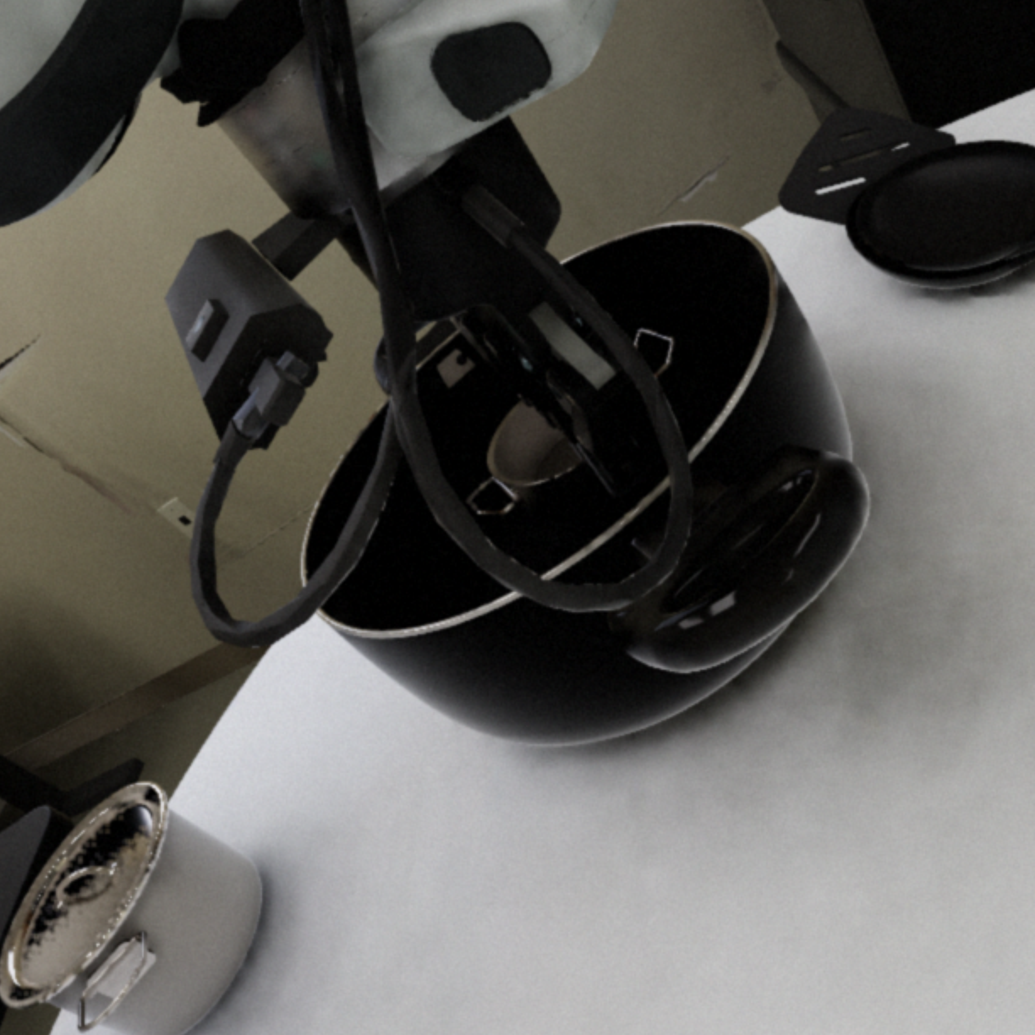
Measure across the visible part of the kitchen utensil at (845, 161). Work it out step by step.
Actual size ≈ 9.0 cm
Opposite edges: (783, 208), (903, 120)
Size in the image = √((903 − 783)² + (208 − 120)²) = 149 px
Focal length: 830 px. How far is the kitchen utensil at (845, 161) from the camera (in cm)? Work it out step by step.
Distance = focal length × actual size ÷ size in the image = 830 × 9.0 ÷ 149 = 50.1 cm
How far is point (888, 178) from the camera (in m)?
0.44
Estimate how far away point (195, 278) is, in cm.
28.8
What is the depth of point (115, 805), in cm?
40.1
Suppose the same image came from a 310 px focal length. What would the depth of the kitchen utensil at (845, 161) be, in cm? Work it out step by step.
Distance = focal length × actual size ÷ size in the image = 310 × 9.0 ÷ 149 = 18.7 cm
